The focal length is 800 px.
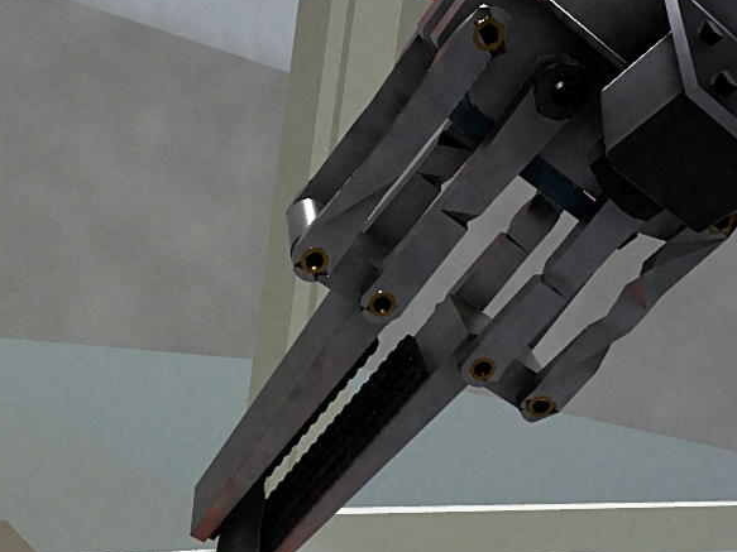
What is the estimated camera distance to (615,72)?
16.9 centimetres

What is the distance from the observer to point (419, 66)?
18.6 centimetres

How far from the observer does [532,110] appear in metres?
0.17

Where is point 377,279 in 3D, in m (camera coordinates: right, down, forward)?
(0.001, 0.001, 0.175)

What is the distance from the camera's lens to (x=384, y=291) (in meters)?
0.18

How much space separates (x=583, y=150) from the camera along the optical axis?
0.572 feet

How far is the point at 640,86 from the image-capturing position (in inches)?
5.68

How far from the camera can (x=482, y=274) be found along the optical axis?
20.8 centimetres

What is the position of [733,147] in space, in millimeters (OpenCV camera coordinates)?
(56, -19, 135)

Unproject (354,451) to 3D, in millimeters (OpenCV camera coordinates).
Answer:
(-4, 44, 198)

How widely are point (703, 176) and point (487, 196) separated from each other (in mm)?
43

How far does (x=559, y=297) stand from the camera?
18.2cm

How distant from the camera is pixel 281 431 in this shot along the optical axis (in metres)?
0.19
